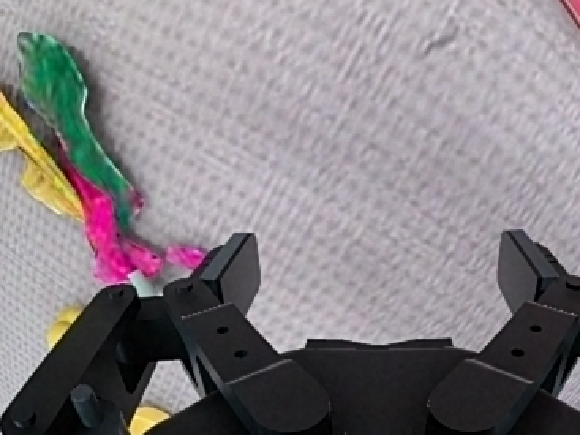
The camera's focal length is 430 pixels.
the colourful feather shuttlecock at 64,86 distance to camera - 21.0cm
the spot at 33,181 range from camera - 24.1cm
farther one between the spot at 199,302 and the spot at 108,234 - the spot at 108,234
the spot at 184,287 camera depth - 10.9cm
